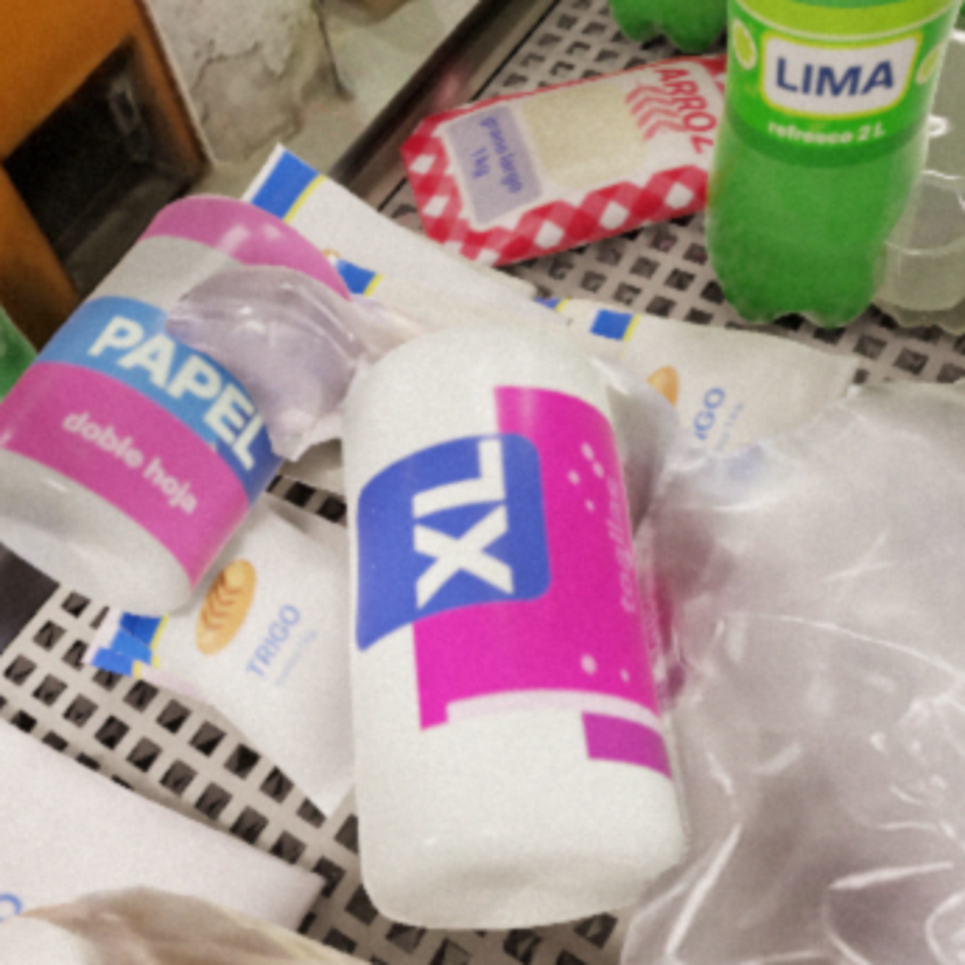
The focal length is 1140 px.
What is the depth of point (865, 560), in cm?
42.7
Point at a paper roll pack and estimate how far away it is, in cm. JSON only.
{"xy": [502, 686], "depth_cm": 33.4}
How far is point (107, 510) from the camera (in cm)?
38.0
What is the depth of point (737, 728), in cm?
36.4
